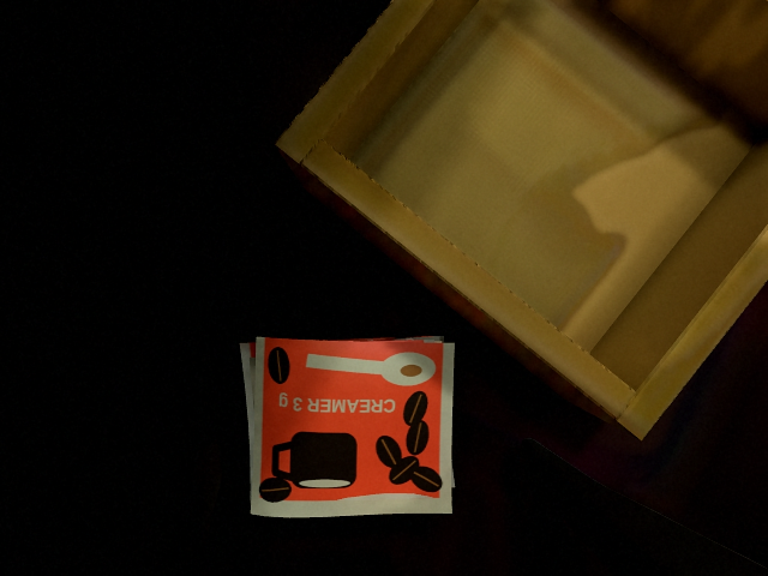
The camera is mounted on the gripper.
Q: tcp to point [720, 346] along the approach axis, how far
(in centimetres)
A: 4.1 cm
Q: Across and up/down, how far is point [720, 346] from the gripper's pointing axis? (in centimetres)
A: right by 12.7 cm; up by 1.5 cm
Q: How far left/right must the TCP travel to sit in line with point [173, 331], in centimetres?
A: left by 7.2 cm
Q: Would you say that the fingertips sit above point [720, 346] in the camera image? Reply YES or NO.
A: NO
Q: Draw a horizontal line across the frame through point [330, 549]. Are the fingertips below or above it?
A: above
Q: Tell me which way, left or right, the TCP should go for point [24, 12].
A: left
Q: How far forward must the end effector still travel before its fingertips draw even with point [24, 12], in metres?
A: 0.085 m
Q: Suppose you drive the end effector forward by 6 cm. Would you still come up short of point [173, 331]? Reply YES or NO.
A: NO
